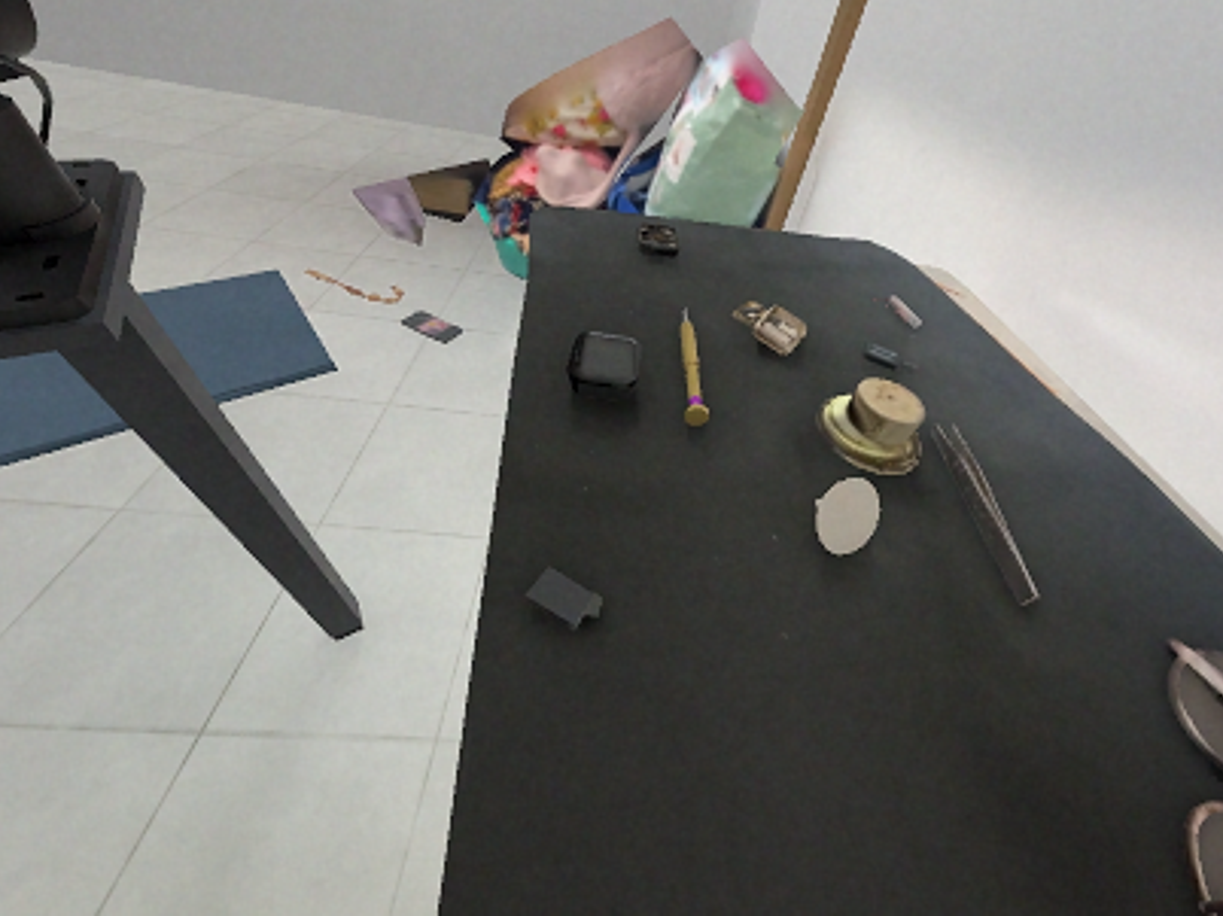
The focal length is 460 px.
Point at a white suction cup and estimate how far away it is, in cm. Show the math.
Position in the image: (850, 515)
Opposite edges: (847, 477), (847, 553)
Apparent span = 553 - 477 = 76 px
Actual span ~ 3.9 cm
Distance from the camera = focal length * actual span / apparent span = 460 * 3.9 / 76 = 23.6 cm
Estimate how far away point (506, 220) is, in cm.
132.3
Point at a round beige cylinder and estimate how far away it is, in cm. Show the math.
Position in the image: (886, 427)
Opposite edges: (866, 468), (873, 377)
Apparent span = sqrt((873 - 866)**2 + (468 - 377)**2) = 91 px
Actual span ~ 5.5 cm
Distance from the camera = focal length * actual span / apparent span = 460 * 5.5 / 91 = 27.8 cm
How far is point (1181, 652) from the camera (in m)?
0.21
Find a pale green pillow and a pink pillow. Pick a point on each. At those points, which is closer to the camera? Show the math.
Pale green pillow: pixel (722, 108), depth ~ 99.8 cm
Pink pillow: pixel (603, 104), depth ~ 113.1 cm
Depths: 99.8 < 113.1
Closer to the camera: pale green pillow
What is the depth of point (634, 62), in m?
1.05
